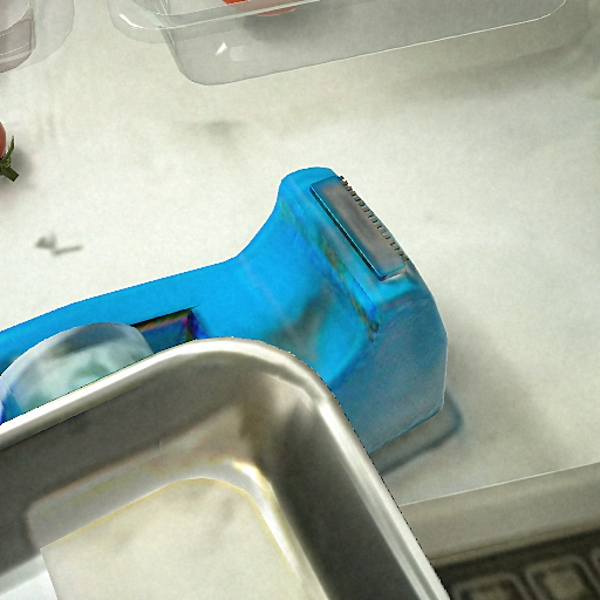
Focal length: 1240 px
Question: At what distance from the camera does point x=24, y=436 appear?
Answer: around 0.220 m

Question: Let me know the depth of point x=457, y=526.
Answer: around 0.250 m

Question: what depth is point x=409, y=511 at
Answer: around 0.249 m

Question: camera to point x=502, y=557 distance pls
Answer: around 0.249 m

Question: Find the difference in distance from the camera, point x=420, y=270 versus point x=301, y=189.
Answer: around 0.066 m

